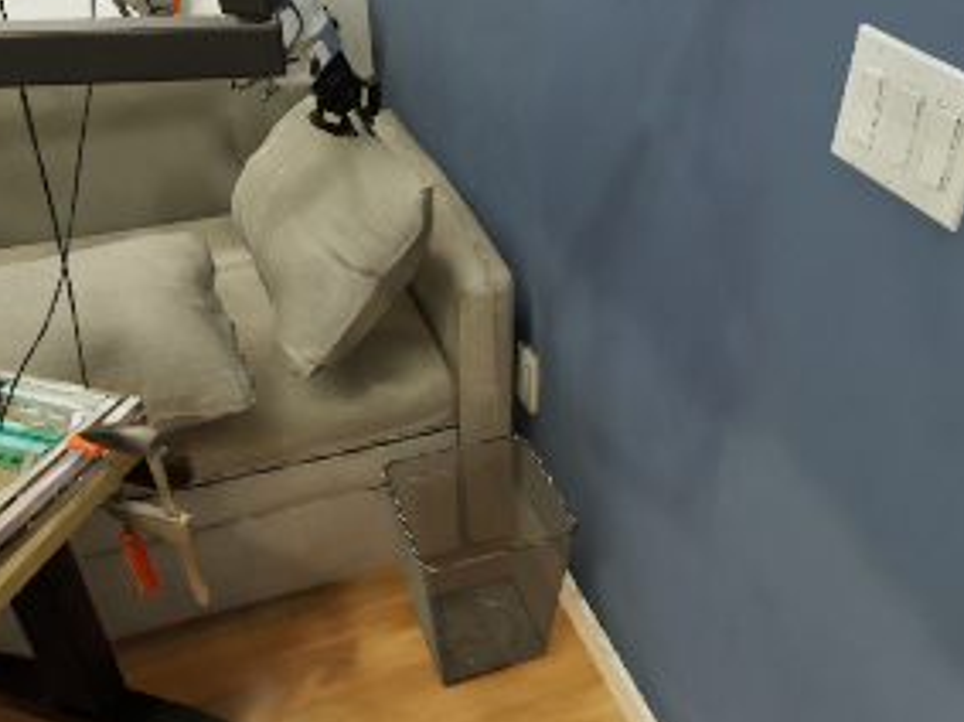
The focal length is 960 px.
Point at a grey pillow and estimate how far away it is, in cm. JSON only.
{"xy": [359, 195], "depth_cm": 148.0}
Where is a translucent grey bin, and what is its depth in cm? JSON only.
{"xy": [492, 594], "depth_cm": 157.6}
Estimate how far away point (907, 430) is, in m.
0.884
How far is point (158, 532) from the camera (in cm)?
107.2
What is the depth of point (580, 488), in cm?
169.7
